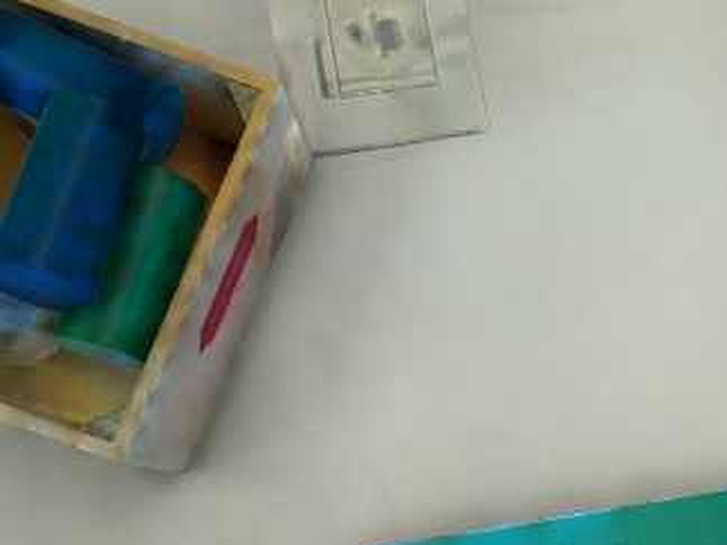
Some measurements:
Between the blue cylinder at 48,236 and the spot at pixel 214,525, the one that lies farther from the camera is the spot at pixel 214,525.
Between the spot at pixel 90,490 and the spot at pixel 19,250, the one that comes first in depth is the spot at pixel 19,250.
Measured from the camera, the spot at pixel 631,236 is thirty-three centimetres away.
